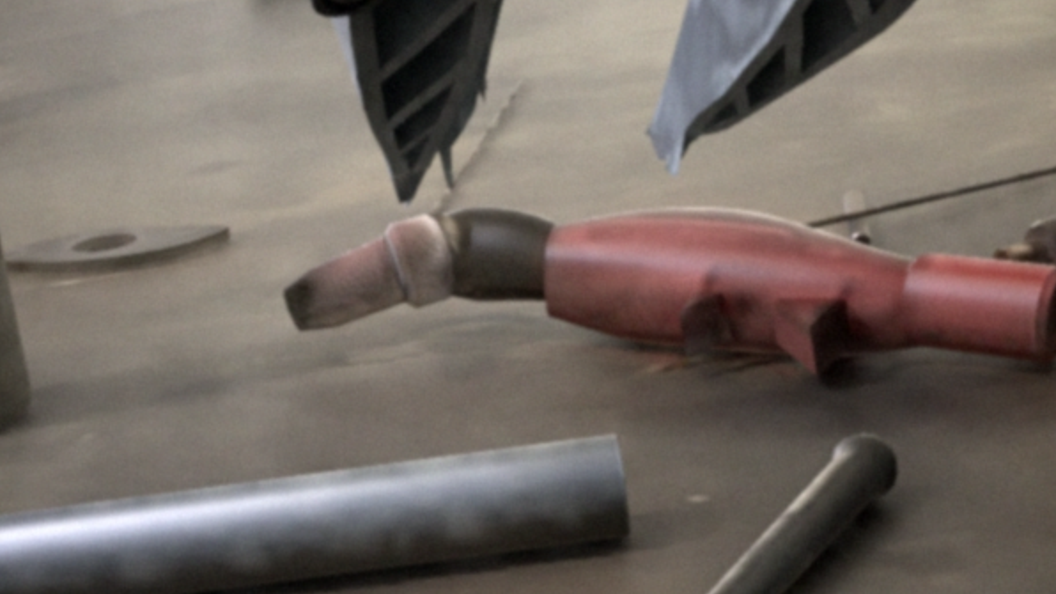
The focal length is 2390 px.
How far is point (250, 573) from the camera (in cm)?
50.7
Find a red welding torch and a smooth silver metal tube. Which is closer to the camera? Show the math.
Red welding torch: pixel (674, 284), depth ≈ 61.9 cm
Smooth silver metal tube: pixel (452, 490), depth ≈ 50.4 cm
Depths: 50.4 < 61.9
Closer to the camera: smooth silver metal tube
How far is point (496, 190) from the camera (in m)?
0.841
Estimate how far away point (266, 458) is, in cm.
59.7
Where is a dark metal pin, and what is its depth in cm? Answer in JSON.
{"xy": [805, 529], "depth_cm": 48.0}
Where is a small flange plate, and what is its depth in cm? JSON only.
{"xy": [50, 257], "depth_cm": 80.9}
